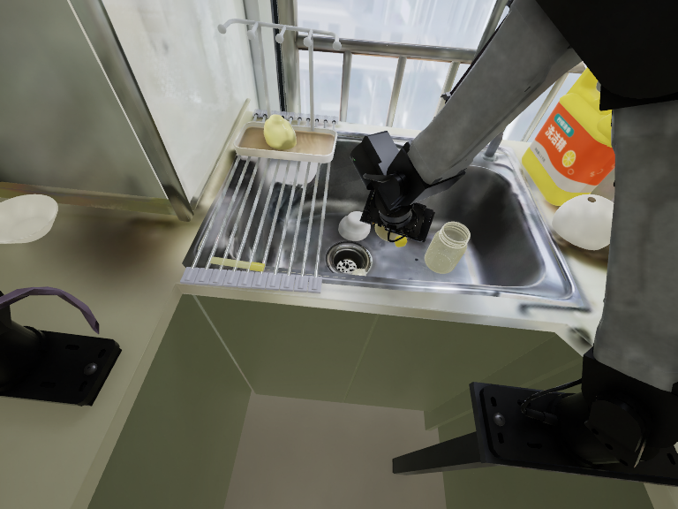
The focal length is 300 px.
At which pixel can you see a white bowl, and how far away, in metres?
(36,210), 0.479 metres

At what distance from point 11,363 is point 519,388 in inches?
21.47

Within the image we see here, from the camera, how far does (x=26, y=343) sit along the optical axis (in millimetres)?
317

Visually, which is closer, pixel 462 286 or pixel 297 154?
pixel 462 286

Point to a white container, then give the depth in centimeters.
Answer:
[359,228], 73.8 centimeters

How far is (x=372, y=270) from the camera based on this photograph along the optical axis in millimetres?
716

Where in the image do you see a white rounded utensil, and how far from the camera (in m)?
(592, 216), 0.498 m

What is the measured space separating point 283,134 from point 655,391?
23.53 inches

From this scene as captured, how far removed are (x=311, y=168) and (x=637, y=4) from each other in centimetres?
60.4

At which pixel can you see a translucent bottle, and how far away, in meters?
[451, 242], 0.639 meters

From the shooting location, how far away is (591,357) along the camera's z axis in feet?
0.84

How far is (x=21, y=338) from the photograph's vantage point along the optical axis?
312 millimetres

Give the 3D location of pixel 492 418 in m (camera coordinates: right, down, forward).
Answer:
(0.166, 0.177, 0.330)

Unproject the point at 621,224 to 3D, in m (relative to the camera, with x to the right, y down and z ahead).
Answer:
(0.193, -0.021, 0.208)

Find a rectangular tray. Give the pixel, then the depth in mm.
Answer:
[315,149], 616 mm

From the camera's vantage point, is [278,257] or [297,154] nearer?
[278,257]

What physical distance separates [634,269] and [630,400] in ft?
0.35

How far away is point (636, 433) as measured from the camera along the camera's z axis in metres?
0.23

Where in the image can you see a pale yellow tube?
(258,265)

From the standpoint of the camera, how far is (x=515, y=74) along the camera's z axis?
0.23 m

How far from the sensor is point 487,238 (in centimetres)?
69.3

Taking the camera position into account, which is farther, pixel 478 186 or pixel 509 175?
pixel 478 186

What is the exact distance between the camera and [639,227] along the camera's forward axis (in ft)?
0.66
